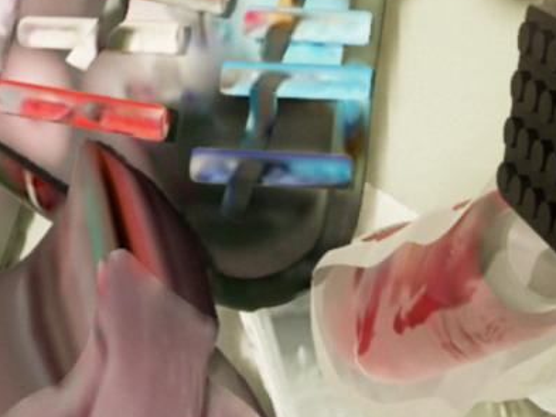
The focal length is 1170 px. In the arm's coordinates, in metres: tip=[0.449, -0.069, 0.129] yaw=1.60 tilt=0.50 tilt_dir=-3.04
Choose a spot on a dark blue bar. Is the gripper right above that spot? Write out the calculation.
Dark blue bar: at (214, 166)
Spot straight below the gripper: (99, 260)
Gap right in the image ≈ 0.036 m
Gap up in the image ≈ 0.031 m
Image right, in the arm's axes = (cos(yaw), sin(yaw)) = (cos(1.60), sin(1.60)) = (-0.029, 1.000)
Image up, in the arm's axes = (-sin(yaw), cos(yaw)) = (-1.000, -0.029)
Move = gap right * image right + gap up * image up = 0.036 * (-0.029, 1.000) + 0.031 * (-1.000, -0.029) = (-0.032, 0.035) m
New position = tip + move = (0.449, -0.069) + (-0.032, 0.035) = (0.417, -0.034) m
Length of the move = sqrt((-0.032)^2 + 0.035^2) = 0.047 m
Lined up (within 0.02 m)? 0.047 >= 0.02, so no
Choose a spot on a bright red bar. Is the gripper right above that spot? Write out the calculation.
Bright red bar: at (27, 102)
Spot straight below the gripper: (99, 260)
Gap right in the image ≈ -0.025 m
Gap up in the image ≈ 0.058 m
Image right, in the arm's axes = (cos(yaw), sin(yaw)) = (cos(1.60), sin(1.60)) = (-0.029, 1.000)
Image up, in the arm's axes = (-sin(yaw), cos(yaw)) = (-1.000, -0.029)
Move = gap right * image right + gap up * image up = -0.025 * (-0.029, 1.000) + 0.058 * (-1.000, -0.029) = (-0.057, -0.027) m
New position = tip + move = (0.449, -0.069) + (-0.057, -0.027) = (0.392, -0.096) m
Length of the move = sqrt((-0.057)^2 + (-0.027)^2) = 0.063 m
Lined up (within 0.02 m)? 0.063 >= 0.02, so no
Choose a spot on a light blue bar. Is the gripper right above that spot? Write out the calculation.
Light blue bar: at (319, 74)
Spot straight below the gripper: (99, 260)
Gap right in the image ≈ 0.069 m
Gap up in the image ≈ 0.059 m
Image right, in the arm's axes = (cos(yaw), sin(yaw)) = (cos(1.60), sin(1.60)) = (-0.029, 1.000)
Image up, in the arm's axes = (-sin(yaw), cos(yaw)) = (-1.000, -0.029)
Move = gap right * image right + gap up * image up = 0.069 * (-0.029, 1.000) + 0.059 * (-1.000, -0.029) = (-0.061, 0.067) m
New position = tip + move = (0.449, -0.069) + (-0.061, 0.067) = (0.388, -0.002) m
Length of the move = sqrt((-0.061)^2 + 0.067^2) = 0.091 m
Lined up (within 0.02 m)? 0.091 >= 0.02, so no
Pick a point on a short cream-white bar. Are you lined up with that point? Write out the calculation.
Short cream-white bar: at (152, 34)
Spot straight below the gripper: (99, 260)
Gap right in the image ≈ 0.017 m
Gap up in the image ≈ 0.079 m
Image right, in the arm's axes = (cos(yaw), sin(yaw)) = (cos(1.60), sin(1.60)) = (-0.029, 1.000)
Image up, in the arm's axes = (-sin(yaw), cos(yaw)) = (-1.000, -0.029)
Move = gap right * image right + gap up * image up = 0.017 * (-0.029, 1.000) + 0.079 * (-1.000, -0.029) = (-0.079, 0.015) m
New position = tip + move = (0.449, -0.069) + (-0.079, 0.015) = (0.370, -0.054) m
Length of the move = sqrt((-0.079)^2 + 0.015^2) = 0.080 m
Lined up (within 0.02 m)? 0.080 >= 0.02, so no
